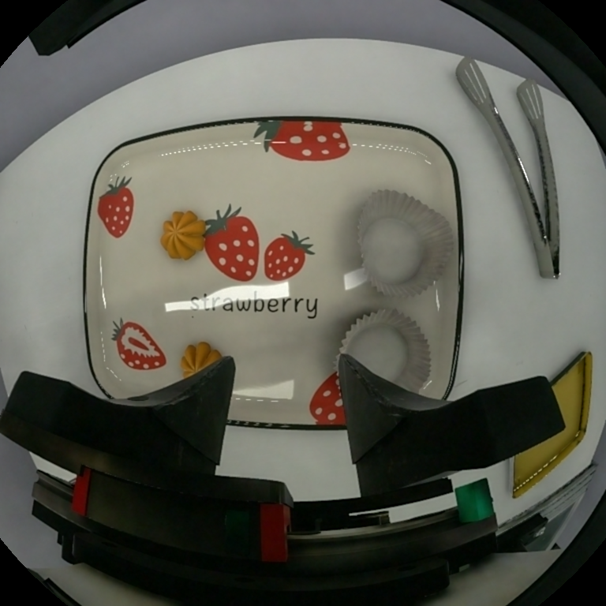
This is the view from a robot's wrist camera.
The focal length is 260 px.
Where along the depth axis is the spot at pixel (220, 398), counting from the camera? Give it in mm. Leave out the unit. 118
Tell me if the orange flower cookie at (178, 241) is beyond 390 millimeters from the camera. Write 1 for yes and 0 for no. 0
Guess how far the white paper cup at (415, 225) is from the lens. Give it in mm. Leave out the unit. 200
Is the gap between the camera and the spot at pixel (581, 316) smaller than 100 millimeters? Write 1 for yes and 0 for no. 0
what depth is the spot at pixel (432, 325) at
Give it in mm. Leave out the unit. 213
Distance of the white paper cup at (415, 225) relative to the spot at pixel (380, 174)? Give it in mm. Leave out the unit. 54
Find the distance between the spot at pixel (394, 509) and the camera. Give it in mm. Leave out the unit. 233
